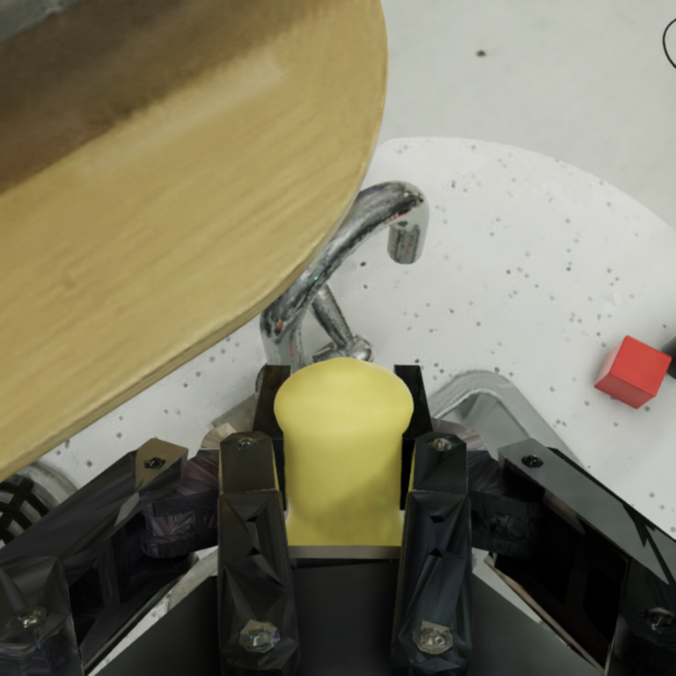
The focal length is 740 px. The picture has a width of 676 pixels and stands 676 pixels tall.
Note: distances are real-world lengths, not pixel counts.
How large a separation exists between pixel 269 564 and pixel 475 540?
0.06m

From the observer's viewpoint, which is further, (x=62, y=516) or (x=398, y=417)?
(x=398, y=417)

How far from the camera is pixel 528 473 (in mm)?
148

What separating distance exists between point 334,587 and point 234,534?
0.063 ft

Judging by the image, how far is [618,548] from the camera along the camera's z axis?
5.09 inches

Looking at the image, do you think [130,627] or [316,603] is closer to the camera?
[316,603]

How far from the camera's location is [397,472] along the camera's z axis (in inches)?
6.75

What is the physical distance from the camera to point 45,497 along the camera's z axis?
1.424 ft

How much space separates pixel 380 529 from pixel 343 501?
0.01 m

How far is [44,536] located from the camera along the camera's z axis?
132mm

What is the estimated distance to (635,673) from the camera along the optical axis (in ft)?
0.37

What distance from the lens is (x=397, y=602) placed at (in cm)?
11.3

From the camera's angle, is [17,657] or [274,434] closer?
[17,657]

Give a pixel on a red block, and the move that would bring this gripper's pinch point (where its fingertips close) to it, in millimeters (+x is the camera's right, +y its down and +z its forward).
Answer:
[626,381], offset (172, 10, 236)

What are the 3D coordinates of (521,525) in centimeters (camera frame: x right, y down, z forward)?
(3.9, 4.0, 15.5)

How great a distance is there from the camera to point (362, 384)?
0.17 metres

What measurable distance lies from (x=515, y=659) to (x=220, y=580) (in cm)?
4.7

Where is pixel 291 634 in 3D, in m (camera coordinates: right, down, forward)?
(-0.007, 0.043, 0.107)
